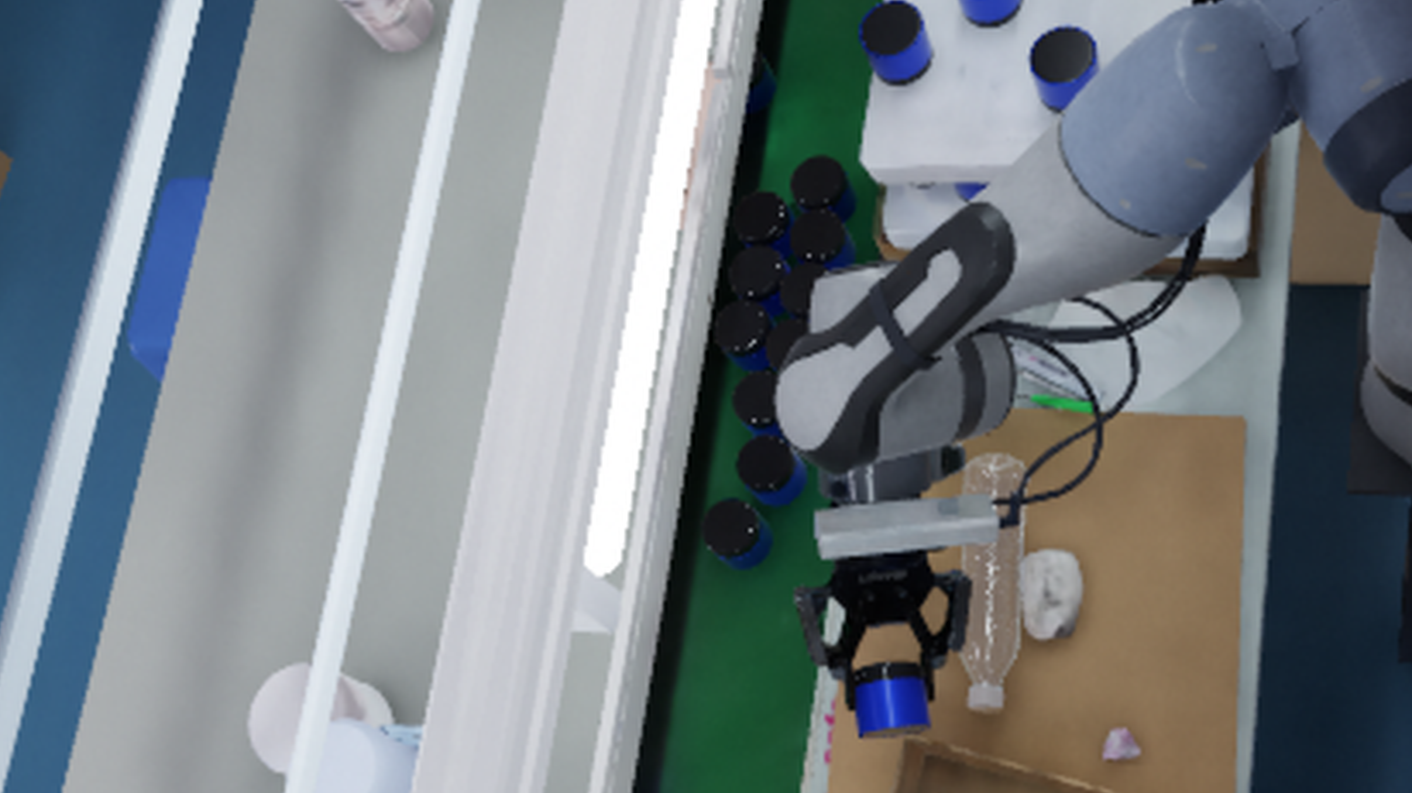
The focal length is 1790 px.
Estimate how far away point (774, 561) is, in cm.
178.8
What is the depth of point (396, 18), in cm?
146.1
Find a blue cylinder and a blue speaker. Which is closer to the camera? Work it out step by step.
Blue cylinder: pixel (908, 39), depth ≈ 160.3 cm
Blue speaker: pixel (884, 691), depth ≈ 142.3 cm
Comparison: 142.3 < 160.3
Closer: blue speaker
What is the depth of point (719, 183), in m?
1.408
